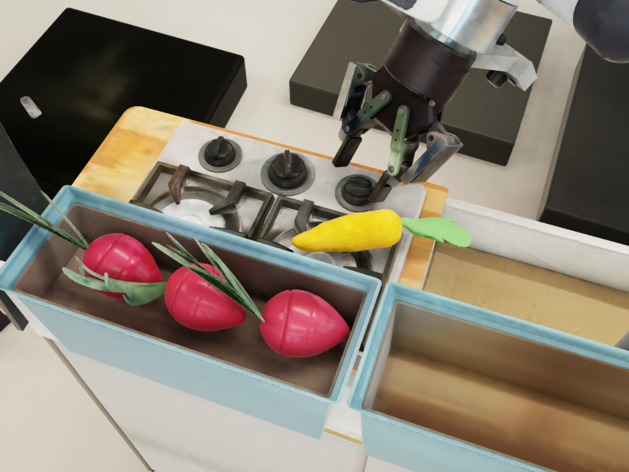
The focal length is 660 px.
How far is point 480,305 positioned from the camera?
0.745 m

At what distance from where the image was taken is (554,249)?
0.729 metres

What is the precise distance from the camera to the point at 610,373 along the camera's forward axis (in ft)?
1.483

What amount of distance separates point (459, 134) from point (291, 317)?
43.08 inches

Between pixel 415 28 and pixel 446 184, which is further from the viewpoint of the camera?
pixel 446 184

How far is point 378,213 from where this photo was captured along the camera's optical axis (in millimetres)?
624

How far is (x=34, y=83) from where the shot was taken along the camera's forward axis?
4.897 ft

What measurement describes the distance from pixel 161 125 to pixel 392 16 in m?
1.039

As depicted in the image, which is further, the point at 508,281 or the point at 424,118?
the point at 508,281

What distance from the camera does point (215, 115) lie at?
146.4 cm

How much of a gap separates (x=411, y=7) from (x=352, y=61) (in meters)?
1.033

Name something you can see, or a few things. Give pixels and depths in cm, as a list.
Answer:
- toy radish (99, 257): 48.3 cm
- stove knob (285, 163): 69.5 cm
- toy carrot (329, 235): 62.2 cm

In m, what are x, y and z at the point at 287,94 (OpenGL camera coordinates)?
(-0.065, 0.345, -1.614)

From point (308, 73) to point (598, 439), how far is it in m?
1.213

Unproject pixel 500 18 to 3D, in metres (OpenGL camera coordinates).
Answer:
(0.157, 0.183, -0.557)

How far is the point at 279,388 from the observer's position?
447 millimetres

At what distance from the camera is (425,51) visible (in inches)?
22.67

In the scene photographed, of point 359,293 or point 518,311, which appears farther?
point 518,311
